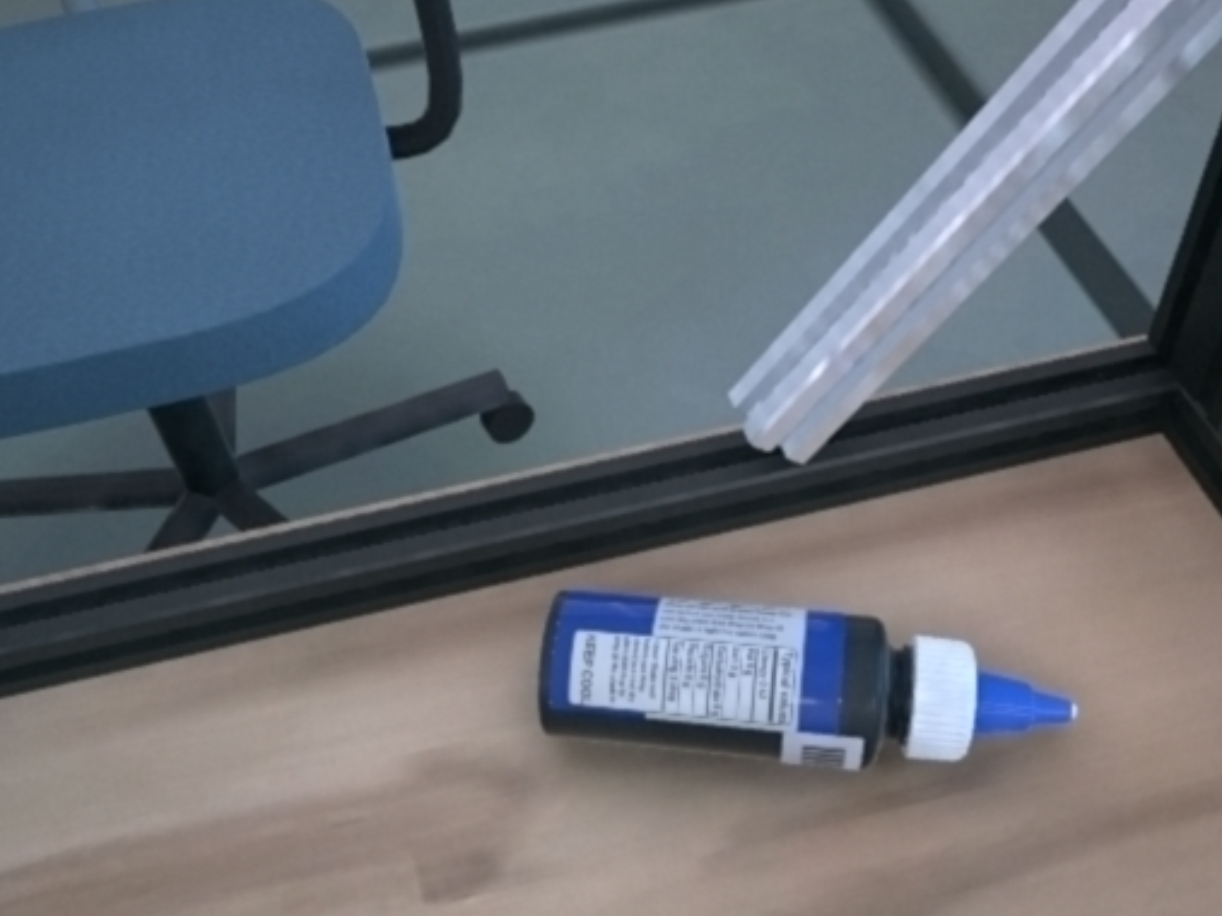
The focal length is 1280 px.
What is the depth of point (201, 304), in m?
0.843
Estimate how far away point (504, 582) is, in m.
0.340
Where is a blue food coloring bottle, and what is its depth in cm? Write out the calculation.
Pixel: (695, 700)
Edges: (539, 660), (913, 697)
Size in the image = √((913 − 539)² + (697 − 660)²) = 376 px
True size ≈ 8.3 cm
Depth = focal length × true size ÷ size in the image = 1280 × 8.3 ÷ 376 = 28.3 cm
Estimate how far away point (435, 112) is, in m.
1.010
